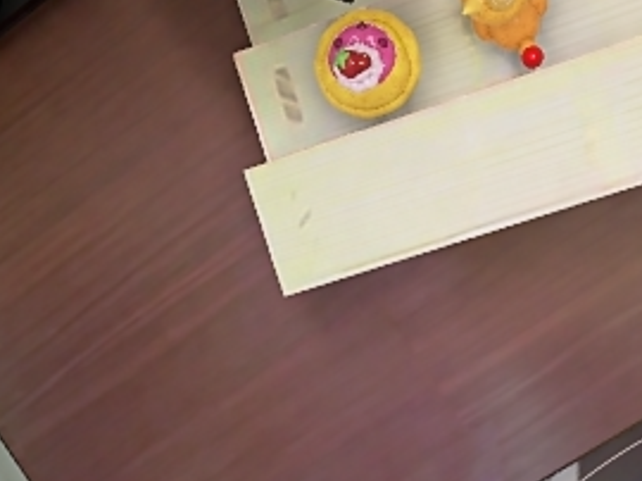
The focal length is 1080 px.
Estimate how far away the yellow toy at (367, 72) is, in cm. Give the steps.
Real size ≈ 5.5 cm
Endpoints: (367, 9), (367, 118)
Size in pixels = 118 − 9 = 109 px
Distance from the camera = focal length × real size ÷ size in pixels = 1080 × 5.5 ÷ 109 = 54.5 cm
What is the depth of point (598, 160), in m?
0.508
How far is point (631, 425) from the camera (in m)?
0.685
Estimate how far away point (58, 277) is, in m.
0.737
